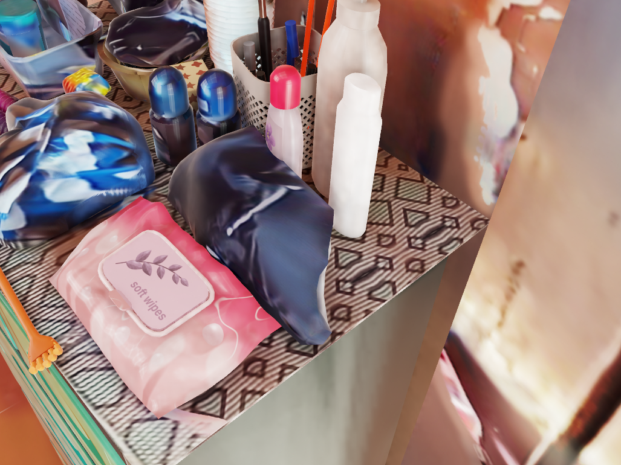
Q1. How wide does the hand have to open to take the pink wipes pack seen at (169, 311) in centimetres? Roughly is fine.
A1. 11

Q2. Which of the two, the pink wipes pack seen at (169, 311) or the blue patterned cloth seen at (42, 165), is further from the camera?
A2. blue patterned cloth

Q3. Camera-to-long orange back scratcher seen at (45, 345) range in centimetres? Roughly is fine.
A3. 48

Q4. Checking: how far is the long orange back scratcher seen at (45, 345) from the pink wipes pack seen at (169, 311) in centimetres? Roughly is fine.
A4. 11

